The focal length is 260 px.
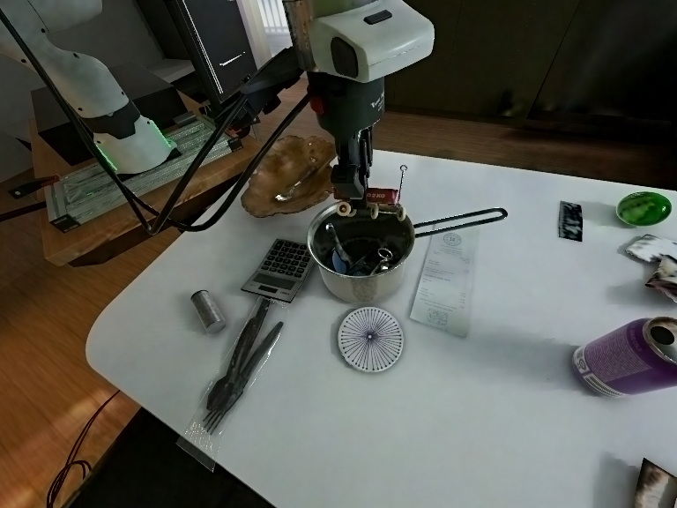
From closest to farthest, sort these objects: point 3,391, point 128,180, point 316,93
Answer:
point 316,93, point 128,180, point 3,391

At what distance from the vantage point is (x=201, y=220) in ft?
2.097

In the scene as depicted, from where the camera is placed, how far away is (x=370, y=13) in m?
0.189

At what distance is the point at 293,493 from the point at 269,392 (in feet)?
0.396

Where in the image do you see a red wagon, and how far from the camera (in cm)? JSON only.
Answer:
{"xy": [380, 193], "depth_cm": 36.2}

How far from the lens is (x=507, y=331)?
0.396 metres

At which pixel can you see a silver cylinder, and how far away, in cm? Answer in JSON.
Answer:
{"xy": [212, 320], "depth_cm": 42.7}

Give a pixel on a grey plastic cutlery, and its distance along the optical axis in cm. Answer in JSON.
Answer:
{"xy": [212, 409], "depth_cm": 35.8}

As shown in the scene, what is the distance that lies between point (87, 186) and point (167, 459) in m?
0.705

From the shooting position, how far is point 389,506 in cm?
29.3

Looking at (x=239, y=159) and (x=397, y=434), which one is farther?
(x=239, y=159)

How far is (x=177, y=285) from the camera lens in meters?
0.522

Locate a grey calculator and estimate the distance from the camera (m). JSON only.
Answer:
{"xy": [284, 283], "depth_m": 0.470}

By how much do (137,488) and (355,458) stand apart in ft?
1.605

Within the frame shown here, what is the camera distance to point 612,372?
0.297 m

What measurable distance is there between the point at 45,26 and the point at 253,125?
0.440 metres

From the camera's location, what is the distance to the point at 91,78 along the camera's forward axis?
0.543 metres

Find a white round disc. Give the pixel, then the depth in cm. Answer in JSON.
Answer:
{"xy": [378, 341], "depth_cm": 39.9}

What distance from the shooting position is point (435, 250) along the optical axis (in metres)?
0.501

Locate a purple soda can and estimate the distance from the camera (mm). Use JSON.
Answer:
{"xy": [613, 354], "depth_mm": 291}

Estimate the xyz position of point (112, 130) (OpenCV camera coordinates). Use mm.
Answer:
(-538, -295, 608)

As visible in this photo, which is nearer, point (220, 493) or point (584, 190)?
point (220, 493)

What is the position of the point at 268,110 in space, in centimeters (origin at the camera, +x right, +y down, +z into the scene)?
(-7.2, -14.7, 26.2)
